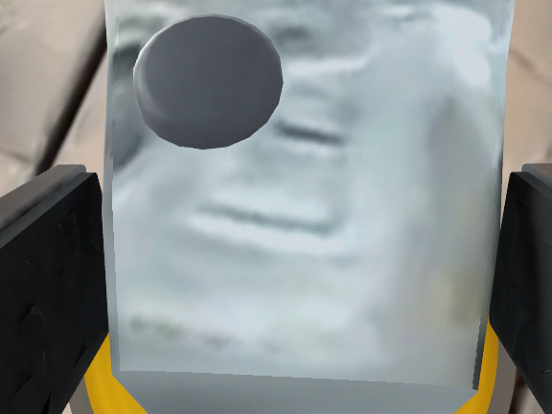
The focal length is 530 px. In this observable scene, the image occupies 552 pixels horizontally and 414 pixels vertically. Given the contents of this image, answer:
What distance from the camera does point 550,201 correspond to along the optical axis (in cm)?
6.1

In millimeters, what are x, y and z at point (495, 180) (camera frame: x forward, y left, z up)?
(66, -27, 3)

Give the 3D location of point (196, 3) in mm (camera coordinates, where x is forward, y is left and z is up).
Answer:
(69, 10, 26)

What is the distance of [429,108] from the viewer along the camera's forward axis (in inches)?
2.53

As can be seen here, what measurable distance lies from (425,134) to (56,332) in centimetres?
4.9

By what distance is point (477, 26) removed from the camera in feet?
0.228

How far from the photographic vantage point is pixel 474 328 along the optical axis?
60mm

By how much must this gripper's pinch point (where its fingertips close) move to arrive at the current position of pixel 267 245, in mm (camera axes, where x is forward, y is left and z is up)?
(-18, 4, 2)

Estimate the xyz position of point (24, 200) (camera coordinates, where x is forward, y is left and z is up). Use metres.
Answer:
(0.061, 0.029, 0.001)

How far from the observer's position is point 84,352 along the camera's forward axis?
68mm

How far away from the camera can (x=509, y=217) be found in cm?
7.2

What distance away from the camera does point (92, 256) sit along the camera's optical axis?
0.071m

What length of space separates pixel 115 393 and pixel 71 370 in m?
0.058

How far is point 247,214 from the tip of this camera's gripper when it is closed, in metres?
0.019

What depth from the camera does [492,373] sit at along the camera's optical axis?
12.0cm

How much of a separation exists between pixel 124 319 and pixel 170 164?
0.061ft

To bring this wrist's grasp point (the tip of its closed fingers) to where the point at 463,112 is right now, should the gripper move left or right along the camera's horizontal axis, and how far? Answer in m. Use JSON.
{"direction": "right", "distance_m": 0.019}

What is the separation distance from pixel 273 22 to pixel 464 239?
36 millimetres

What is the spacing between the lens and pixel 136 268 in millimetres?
61

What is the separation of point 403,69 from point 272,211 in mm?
24
